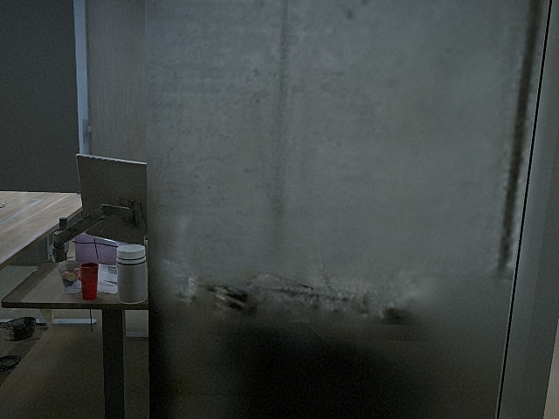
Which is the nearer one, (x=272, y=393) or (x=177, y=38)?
(x=177, y=38)

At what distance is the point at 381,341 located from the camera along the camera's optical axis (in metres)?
2.19

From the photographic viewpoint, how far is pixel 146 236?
7.491ft

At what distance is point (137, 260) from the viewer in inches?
83.06

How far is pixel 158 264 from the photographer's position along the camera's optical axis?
2101mm

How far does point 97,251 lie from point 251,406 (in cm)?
100.1

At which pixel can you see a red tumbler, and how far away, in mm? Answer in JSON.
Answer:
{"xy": [92, 269], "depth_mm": 2133}

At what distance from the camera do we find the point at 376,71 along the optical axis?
1.98 meters

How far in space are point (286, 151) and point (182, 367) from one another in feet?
3.06

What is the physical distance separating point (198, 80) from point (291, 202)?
21.35 inches

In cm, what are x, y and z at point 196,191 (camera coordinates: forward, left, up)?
(205.1, 29.9, 6.5)

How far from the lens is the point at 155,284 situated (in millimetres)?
2117

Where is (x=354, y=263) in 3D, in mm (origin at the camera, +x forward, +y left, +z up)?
(2125, -280, -201)

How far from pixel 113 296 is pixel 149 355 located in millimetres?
271

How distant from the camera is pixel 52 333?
3559 millimetres

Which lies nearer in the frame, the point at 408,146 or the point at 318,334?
the point at 408,146

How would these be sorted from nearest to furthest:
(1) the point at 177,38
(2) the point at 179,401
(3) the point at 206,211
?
(1) the point at 177,38, (3) the point at 206,211, (2) the point at 179,401

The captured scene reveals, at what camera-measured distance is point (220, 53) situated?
195.0 centimetres
